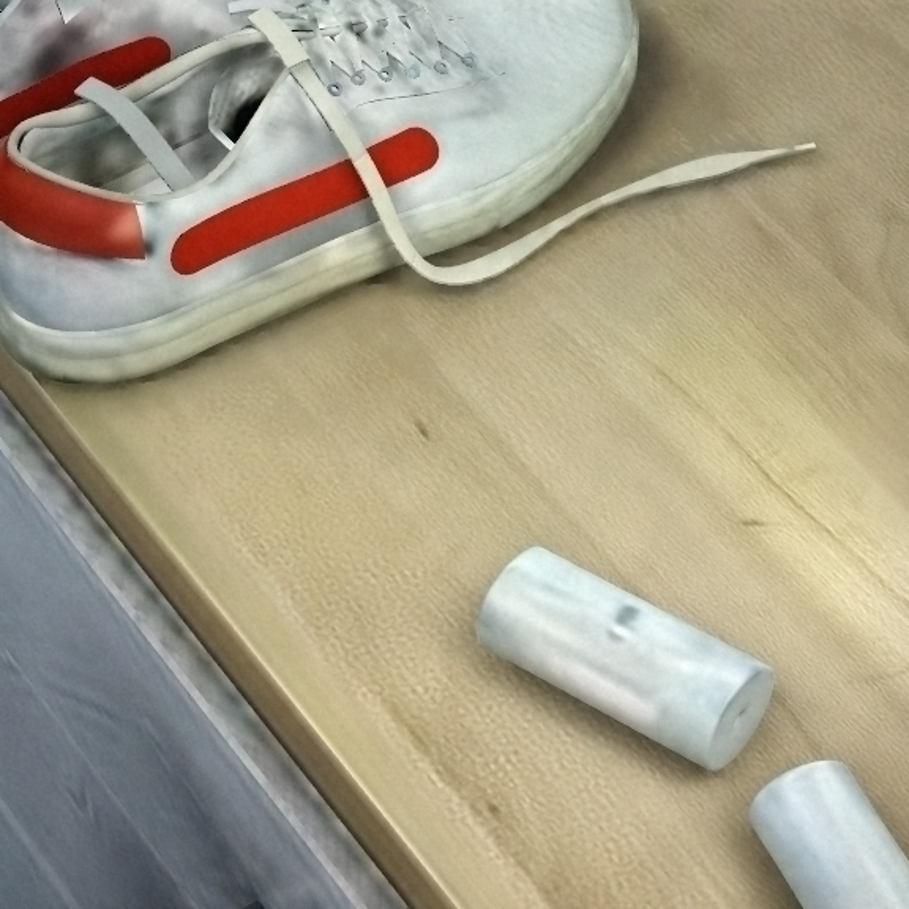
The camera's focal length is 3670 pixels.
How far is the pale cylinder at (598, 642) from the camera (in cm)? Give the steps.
Real size ≈ 8.5 cm
Edge pixels: (492, 585), (757, 728)
Apparent size = √((757 − 492)² + (728 − 585)²) = 301 px
Depth = focal length × real size / apparent size = 3670 × 8.5 / 301 = 103.6 cm
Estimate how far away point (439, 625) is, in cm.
107.7
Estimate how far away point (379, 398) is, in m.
1.137
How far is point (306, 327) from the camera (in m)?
1.157
